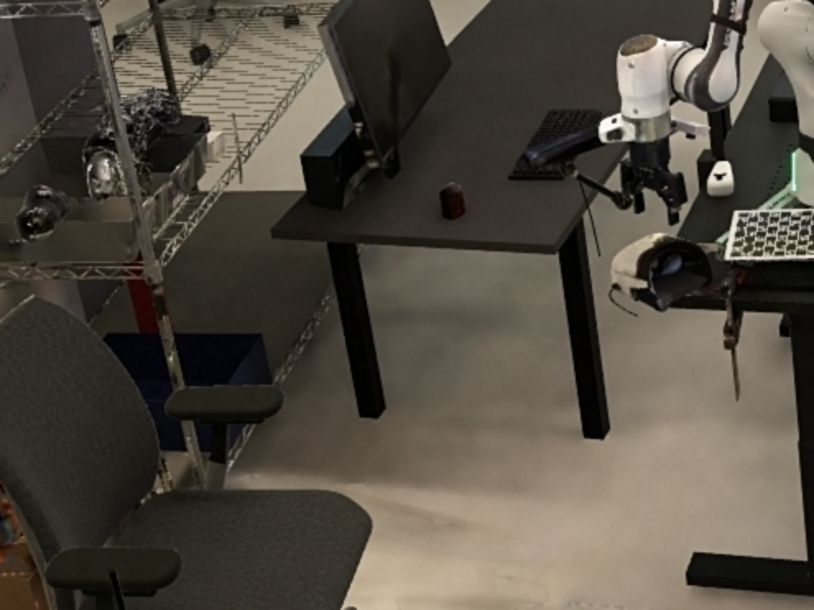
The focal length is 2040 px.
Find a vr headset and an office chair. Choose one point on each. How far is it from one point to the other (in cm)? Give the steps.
Vr headset: pixel (645, 275), depth ≈ 371.7 cm
Office chair: pixel (60, 439), depth ≈ 364.8 cm
Gap across the image ≈ 109.2 cm
Depth gap = 371.7 - 364.8 = 6.9 cm
Straight-line distance = √(gap across the image² + depth gap²) = √(109.2² + 6.9²) = 109.4 cm
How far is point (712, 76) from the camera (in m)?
3.59
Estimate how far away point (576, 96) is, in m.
5.02
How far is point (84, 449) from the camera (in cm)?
371.0
